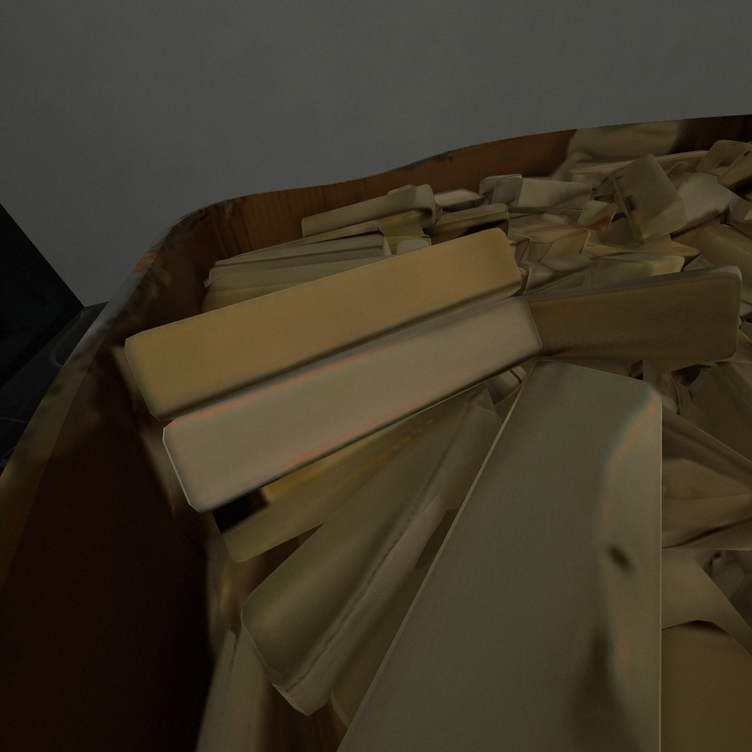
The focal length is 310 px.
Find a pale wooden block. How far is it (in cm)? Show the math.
Pixel: (349, 406)
Endpoints: (175, 472), (535, 323)
Size in the image = sqrt((535 - 175)^2 + (472 - 323)^2) = 390 px
Real size: about 10.6 cm
Distance = focal length * real size / size in the image = 310 * 10.6 / 390 = 8.4 cm
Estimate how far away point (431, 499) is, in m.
0.070
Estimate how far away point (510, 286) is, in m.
0.093
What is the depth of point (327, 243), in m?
0.165
